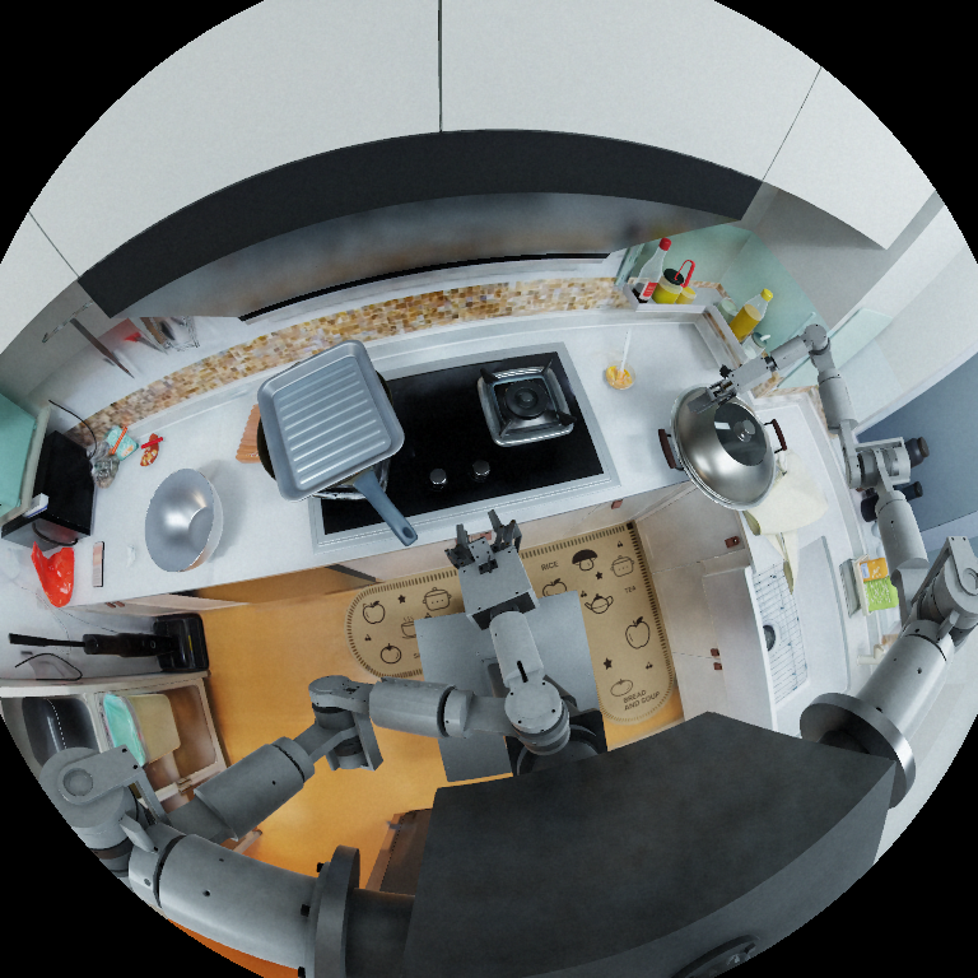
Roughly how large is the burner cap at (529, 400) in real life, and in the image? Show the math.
Physical size ≈ 11.6 cm
Endpoints: (504, 400), (547, 400)
Size in pixels = 547 - 504 = 43 px
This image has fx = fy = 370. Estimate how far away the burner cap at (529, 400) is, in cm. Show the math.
Distance = focal length × physical size / size in pixels = 370 × 11.6 / 43 = 99.8 cm
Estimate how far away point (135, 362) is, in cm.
66.8
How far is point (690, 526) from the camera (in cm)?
122.8
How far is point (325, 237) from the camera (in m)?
0.351
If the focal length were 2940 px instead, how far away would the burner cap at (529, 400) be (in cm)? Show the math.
Distance = focal length × physical size / size in pixels = 2940 × 11.6 / 43 = 793.1 cm
